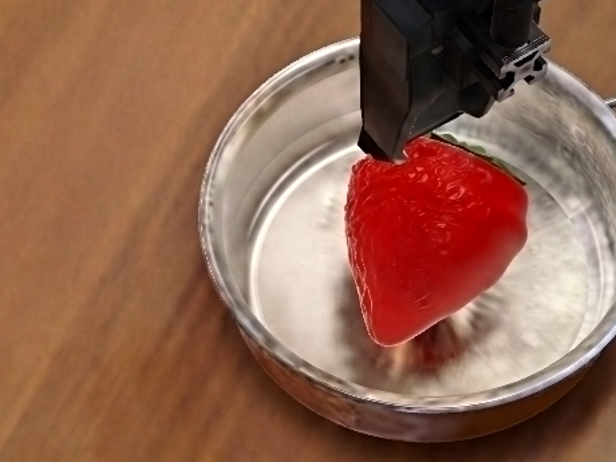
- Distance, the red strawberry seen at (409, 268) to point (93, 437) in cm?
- about 7.7 centimeters
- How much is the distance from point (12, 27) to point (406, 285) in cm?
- about 13.1 centimeters
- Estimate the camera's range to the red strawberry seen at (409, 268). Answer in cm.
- about 42.9 centimeters
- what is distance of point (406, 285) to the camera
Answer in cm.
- about 43.0 centimeters
